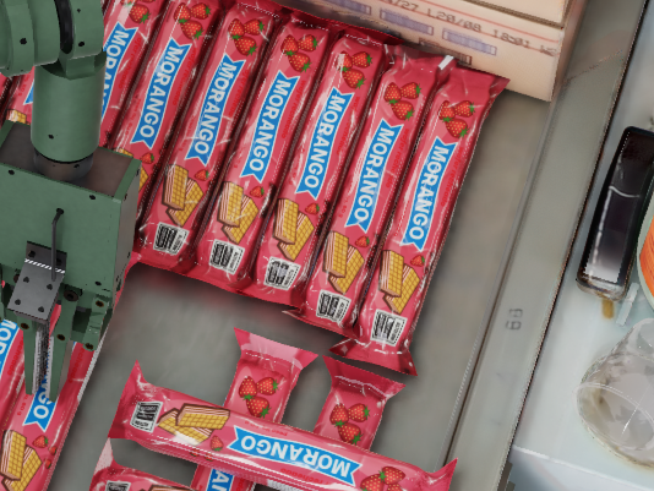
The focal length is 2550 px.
Please report the distance between the lens and the spot at pixel (45, 408).
Options: 1.79 m | 0.39 m | 0.18 m | 0.83 m
-> 1.79 m
Could you estimate how far the spot at pixel (446, 60) is from the camera?
Options: 1.91 m | 0.98 m
-> 1.91 m
From where this photo was taken, how far away is the spot at pixel (488, 374)?
Options: 1.00 m | 3.30 m | 1.82 m | 0.55 m
-> 1.82 m
depth of the spot at pixel (430, 267)
Options: 0.66 m | 1.10 m | 0.39 m | 1.85 m
-> 1.85 m
Tell me the distance from the viewpoint to the spot at pixel (172, 235).
Options: 0.25 m | 0.94 m | 0.48 m | 1.85 m
-> 1.85 m
What's the camera's distance to the spot at pixel (592, 244)?
Options: 2.86 m | 1.88 m
-> 1.88 m
